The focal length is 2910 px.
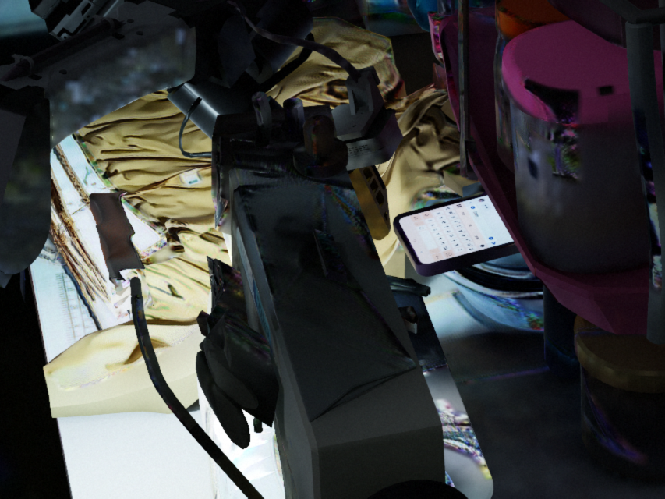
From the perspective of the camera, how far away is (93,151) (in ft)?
8.34

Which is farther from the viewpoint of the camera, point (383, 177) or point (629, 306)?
point (383, 177)

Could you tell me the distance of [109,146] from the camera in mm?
2556

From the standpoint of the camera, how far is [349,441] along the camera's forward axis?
1827 millimetres

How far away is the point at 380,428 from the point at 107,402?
57.9 centimetres

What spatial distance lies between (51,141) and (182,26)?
0.509ft

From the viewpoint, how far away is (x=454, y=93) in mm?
2257

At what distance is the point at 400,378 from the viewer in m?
1.87

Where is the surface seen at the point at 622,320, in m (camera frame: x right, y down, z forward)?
(0.204, 0.050, 2.045)

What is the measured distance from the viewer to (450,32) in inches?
91.36

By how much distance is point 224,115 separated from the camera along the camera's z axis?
213.3 cm

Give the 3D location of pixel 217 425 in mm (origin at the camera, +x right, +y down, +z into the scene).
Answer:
(-86, 132, 2192)

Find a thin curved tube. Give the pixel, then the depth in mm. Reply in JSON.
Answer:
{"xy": [221, 461], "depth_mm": 2033}

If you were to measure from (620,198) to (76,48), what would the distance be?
0.40m

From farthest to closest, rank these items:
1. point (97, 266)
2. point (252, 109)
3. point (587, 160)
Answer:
point (97, 266)
point (252, 109)
point (587, 160)

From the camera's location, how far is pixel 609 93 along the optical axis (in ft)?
6.55

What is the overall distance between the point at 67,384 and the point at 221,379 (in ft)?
1.56

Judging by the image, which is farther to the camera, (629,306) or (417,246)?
(417,246)
